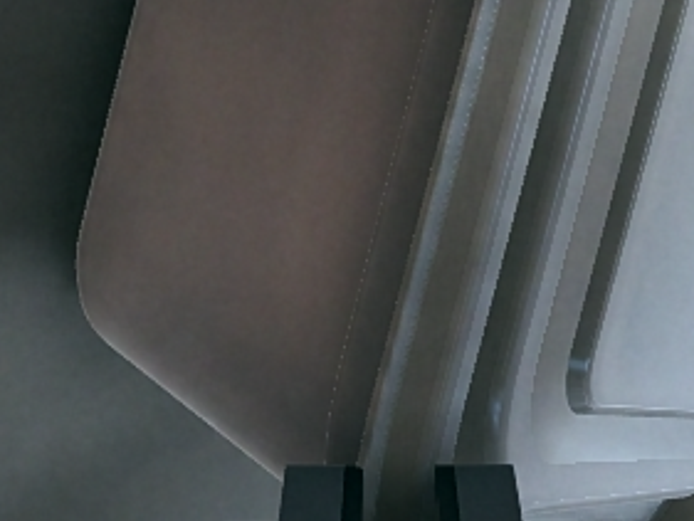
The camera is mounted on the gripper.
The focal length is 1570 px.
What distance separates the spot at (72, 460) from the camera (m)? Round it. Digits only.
0.20

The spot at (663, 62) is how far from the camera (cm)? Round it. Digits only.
15

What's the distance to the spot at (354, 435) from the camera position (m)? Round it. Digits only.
0.14

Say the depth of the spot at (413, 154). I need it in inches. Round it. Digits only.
6

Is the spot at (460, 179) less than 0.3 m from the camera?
yep

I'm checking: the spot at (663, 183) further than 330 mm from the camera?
nope

